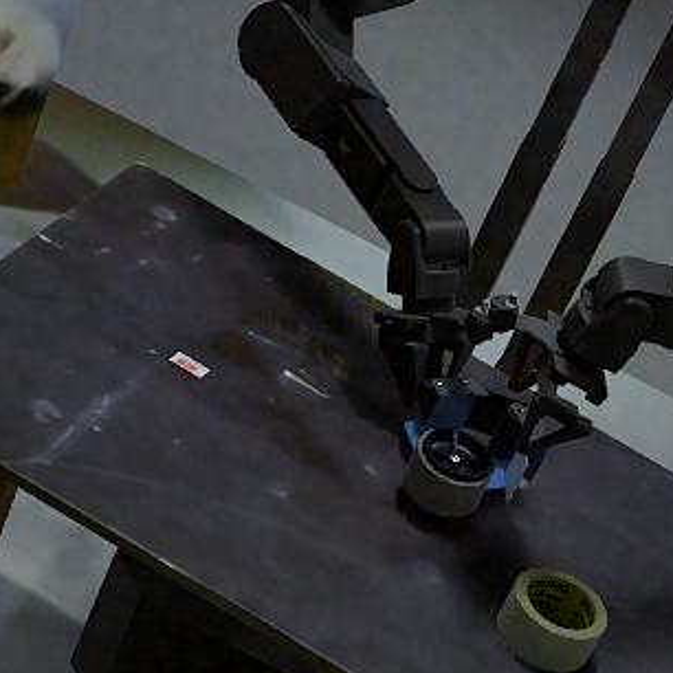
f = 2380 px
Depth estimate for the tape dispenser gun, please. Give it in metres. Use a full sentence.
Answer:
The distance between the lens and the tape dispenser gun is 2.54 m.
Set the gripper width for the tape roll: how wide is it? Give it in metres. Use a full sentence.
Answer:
The physical width of the tape roll comes out to 0.10 m.
